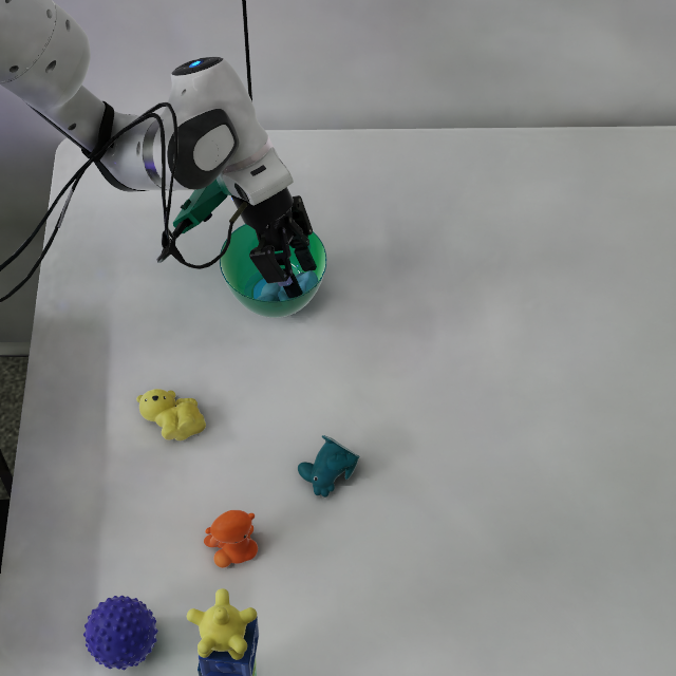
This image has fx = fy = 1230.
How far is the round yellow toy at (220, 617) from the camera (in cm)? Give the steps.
Real size ≈ 6.6 cm
Edges: (209, 654), (228, 592)
Size in the image = √((228 - 209)² + (654 - 592)²) = 65 px
Depth = focal length · real size / size in the image = 1230 · 6.6 / 65 = 124.9 cm
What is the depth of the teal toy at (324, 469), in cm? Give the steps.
Real size ≈ 6.6 cm
Edges: (312, 485), (344, 446)
Size in the image = √((344 - 312)² + (485 - 446)²) = 50 px
Depth = focal length · real size / size in the image = 1230 · 6.6 / 50 = 162.4 cm
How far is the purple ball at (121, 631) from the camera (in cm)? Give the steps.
Real size ≈ 8.5 cm
Edges: (98, 663), (142, 602)
Size in the image = √((142 - 98)² + (663 - 602)²) = 75 px
Depth = focal length · real size / size in the image = 1230 · 8.5 / 75 = 139.4 cm
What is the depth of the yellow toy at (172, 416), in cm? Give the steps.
Real size ≈ 7.7 cm
Edges: (160, 388), (183, 440)
Size in the image = √((183 - 160)² + (440 - 388)²) = 57 px
Depth = focal length · real size / size in the image = 1230 · 7.7 / 57 = 166.2 cm
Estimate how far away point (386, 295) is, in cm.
180.1
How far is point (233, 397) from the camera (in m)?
1.70
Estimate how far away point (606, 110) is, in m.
1.98
